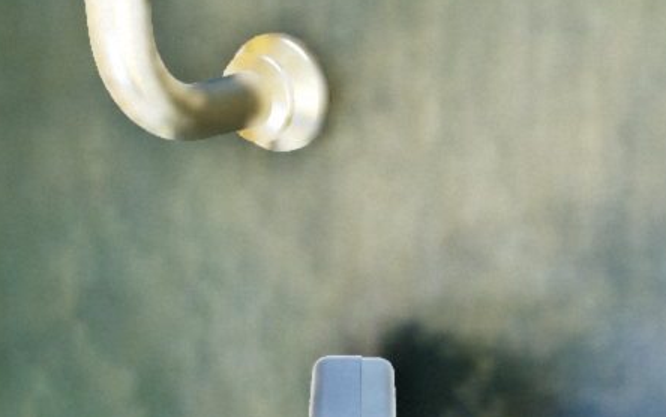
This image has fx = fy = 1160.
As far as I can tell, the spot at pixel (515, 206) is 14 centimeters from the camera.
The spot at pixel (83, 11) sits 18 centimeters from the camera.
The camera's distance to the spot at pixel (21, 60) comes out to 19 centimeters.
The camera's distance to the spot at pixel (81, 179) comes out to 19 centimeters.
The distance between the lens and the spot at pixel (413, 380) is 16 centimeters.
Of the spot at pixel (32, 228) and the spot at pixel (236, 222), the more distant from the viewpoint is the spot at pixel (32, 228).
